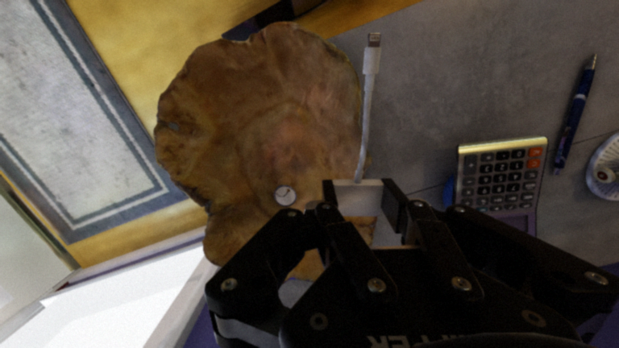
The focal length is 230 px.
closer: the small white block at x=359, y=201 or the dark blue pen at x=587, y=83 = small white block
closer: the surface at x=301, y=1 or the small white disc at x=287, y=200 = small white disc at x=287, y=200
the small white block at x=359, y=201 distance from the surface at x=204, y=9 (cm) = 108
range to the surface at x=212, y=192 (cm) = 28
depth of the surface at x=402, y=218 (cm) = 13
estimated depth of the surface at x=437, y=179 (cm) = 32
